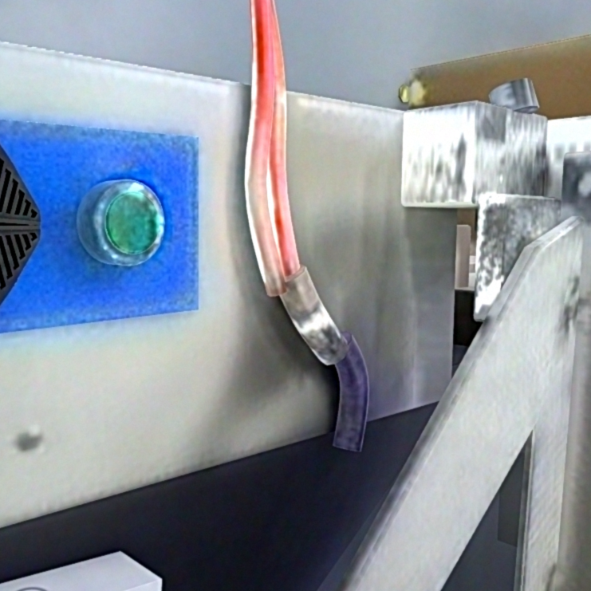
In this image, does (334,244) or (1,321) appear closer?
(1,321)

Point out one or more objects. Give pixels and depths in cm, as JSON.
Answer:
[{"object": "green button", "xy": [131, 222], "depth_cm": 24.0}]

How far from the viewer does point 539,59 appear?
135.5cm

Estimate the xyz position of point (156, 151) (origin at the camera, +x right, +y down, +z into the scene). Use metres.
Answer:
(-0.053, -0.055, 0.261)

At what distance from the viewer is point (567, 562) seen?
0.381 metres

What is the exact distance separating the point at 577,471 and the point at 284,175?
0.224m

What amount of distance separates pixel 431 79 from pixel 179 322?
1377mm

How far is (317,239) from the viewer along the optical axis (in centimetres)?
32.8

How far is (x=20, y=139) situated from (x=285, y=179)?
0.370 ft

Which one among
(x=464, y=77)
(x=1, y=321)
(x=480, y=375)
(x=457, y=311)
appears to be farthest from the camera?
(x=464, y=77)

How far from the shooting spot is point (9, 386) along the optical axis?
0.228 meters

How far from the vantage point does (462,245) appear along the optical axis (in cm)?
50.6

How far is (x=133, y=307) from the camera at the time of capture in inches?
10.20

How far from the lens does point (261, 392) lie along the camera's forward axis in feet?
1.018

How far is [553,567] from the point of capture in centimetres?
38.1

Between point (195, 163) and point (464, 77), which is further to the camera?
point (464, 77)

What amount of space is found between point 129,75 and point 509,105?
204 millimetres

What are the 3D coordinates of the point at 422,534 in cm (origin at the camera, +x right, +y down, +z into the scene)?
(5.2, 9.9, 29.0)
